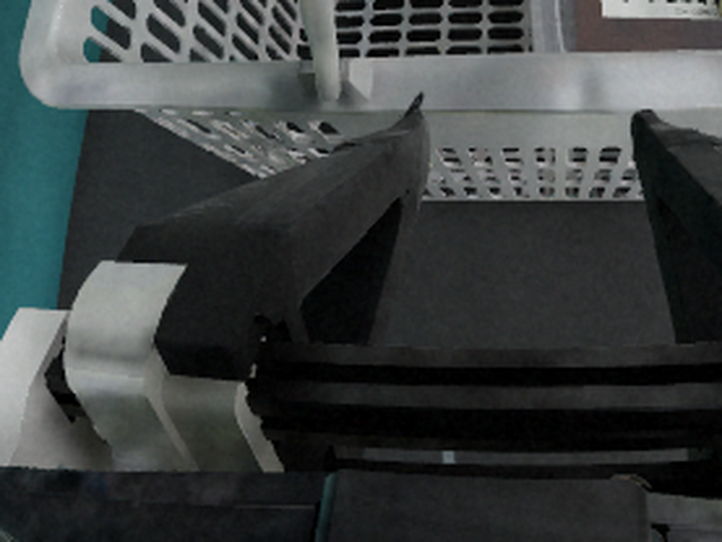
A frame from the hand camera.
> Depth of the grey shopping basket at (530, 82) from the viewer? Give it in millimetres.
232 mm.
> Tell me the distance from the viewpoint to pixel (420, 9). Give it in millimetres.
518 mm.
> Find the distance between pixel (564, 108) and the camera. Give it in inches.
9.0 in.
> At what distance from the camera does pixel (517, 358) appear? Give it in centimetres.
9.0 cm.
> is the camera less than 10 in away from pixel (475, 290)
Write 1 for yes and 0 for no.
0
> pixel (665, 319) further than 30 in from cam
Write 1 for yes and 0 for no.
0
